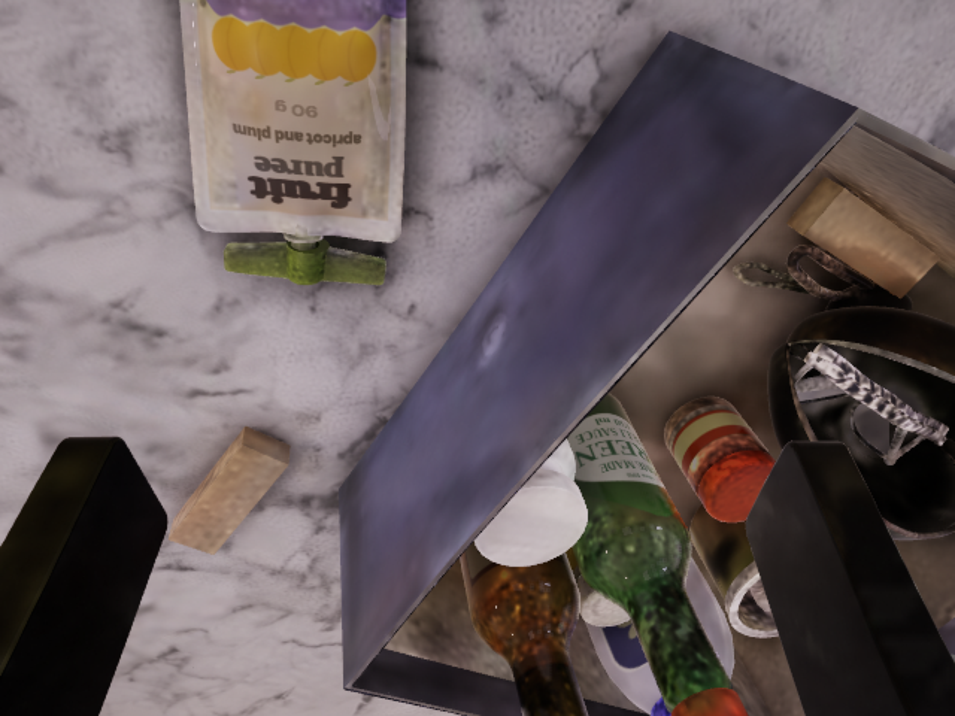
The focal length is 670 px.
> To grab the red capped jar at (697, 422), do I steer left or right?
With the gripper as reference, the red capped jar at (697, 422) sits to the right.
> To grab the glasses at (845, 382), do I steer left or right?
With the gripper as reference, the glasses at (845, 382) sits to the right.
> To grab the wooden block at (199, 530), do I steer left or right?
With the gripper as reference, the wooden block at (199, 530) sits to the left.
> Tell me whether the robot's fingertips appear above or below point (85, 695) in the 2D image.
In the 2D image, the robot's fingertips are above point (85, 695).
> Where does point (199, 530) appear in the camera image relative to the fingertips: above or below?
In the camera image, point (199, 530) is below the fingertips.
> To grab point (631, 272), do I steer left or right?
With the gripper as reference, point (631, 272) sits to the right.
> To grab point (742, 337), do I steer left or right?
With the gripper as reference, point (742, 337) sits to the right.
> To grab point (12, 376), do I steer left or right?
With the gripper as reference, point (12, 376) sits to the left.
